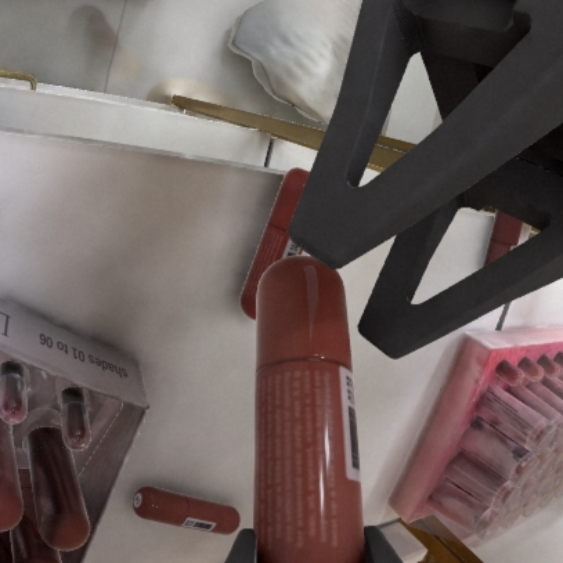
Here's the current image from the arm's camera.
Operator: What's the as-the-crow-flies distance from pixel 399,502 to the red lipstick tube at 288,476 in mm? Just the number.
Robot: 377
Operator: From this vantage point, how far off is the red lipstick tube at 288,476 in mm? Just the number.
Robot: 88
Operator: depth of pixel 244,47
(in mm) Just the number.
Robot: 1063
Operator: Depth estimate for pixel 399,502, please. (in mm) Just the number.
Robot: 412
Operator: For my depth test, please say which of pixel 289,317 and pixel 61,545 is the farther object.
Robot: pixel 61,545
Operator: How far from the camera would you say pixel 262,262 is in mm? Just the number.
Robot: 241
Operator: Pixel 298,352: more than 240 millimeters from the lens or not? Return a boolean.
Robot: false
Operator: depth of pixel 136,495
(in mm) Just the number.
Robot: 273
